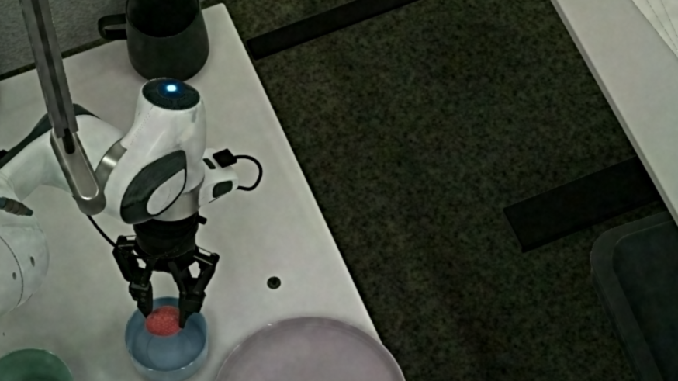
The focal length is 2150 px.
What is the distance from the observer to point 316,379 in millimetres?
2934

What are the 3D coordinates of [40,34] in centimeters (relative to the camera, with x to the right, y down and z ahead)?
(-23.7, -12.4, 171.2)

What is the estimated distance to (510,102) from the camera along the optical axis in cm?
380.7

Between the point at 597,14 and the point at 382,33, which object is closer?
the point at 597,14

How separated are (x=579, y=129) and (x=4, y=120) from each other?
1.118 meters

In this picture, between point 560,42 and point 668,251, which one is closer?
point 668,251

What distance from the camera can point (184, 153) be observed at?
2.549 m

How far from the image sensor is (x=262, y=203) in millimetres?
3064

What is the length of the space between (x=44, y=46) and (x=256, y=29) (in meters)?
2.162

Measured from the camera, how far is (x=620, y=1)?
3.041 m

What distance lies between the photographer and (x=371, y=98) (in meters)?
3.812

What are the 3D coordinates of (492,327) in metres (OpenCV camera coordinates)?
(0.257, 0.231, 3.604)

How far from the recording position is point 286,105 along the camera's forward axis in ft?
12.488

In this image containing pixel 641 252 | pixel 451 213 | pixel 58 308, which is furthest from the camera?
pixel 451 213

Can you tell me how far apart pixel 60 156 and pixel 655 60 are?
1.311 metres

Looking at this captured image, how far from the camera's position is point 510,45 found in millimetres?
3861

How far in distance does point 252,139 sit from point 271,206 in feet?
0.373
